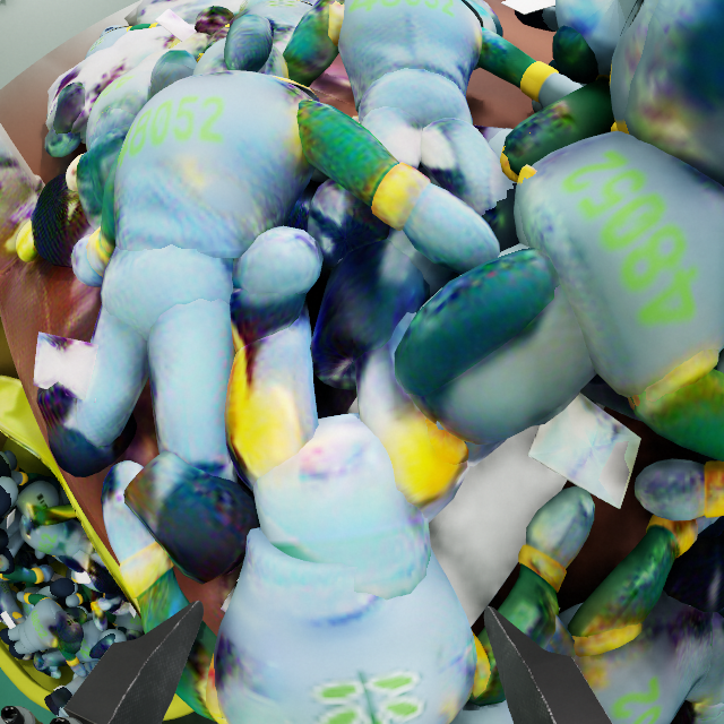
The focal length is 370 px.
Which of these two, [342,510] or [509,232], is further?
[509,232]

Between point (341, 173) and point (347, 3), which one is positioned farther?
point (347, 3)

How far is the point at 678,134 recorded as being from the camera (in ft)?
0.191

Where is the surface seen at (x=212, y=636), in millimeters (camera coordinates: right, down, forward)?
(-52, 96, 98)

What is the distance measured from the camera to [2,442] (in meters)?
0.445

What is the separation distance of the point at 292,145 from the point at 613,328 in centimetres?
12.6

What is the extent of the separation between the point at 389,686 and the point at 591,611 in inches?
3.39

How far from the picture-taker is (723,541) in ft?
0.337

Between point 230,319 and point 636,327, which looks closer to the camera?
point 636,327

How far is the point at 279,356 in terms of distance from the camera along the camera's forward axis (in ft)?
0.441

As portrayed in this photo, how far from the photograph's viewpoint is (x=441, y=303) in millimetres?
109

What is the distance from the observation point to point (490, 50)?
168mm

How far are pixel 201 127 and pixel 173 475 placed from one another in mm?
122

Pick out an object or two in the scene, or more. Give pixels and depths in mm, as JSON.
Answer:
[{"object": "plush doll", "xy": [37, 626], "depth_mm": 325}]

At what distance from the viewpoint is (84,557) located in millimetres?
429

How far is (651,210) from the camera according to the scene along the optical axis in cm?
6.8

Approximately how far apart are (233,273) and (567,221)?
0.113m

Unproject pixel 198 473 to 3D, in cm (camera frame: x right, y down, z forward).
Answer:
(-5.6, 3.8, 11.6)
